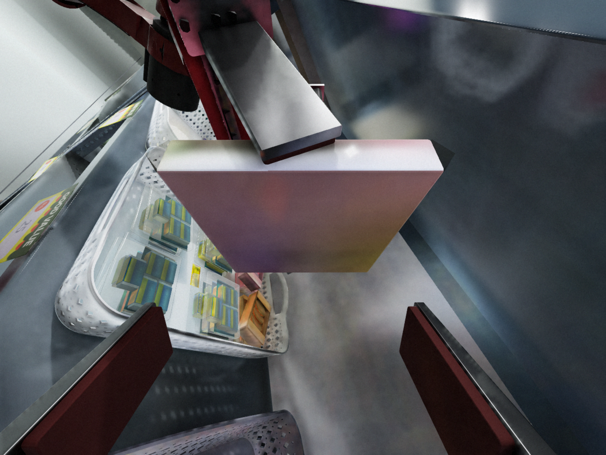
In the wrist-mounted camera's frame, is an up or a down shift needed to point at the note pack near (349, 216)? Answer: Up
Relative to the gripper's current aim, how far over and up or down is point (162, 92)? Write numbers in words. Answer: One hundred sixty-three millimetres left and one hundred thirty-three millimetres up
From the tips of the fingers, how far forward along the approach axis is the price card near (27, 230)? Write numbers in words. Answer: One hundred forty-three millimetres
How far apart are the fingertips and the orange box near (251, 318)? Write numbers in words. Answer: Three hundred twenty-eight millimetres
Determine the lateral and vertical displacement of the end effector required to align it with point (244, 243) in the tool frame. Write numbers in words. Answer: Twenty millimetres left and twenty-six millimetres up
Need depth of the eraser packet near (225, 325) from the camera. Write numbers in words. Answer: Three hundred twenty-five millimetres
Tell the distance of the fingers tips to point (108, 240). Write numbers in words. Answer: Two hundred ninety-one millimetres
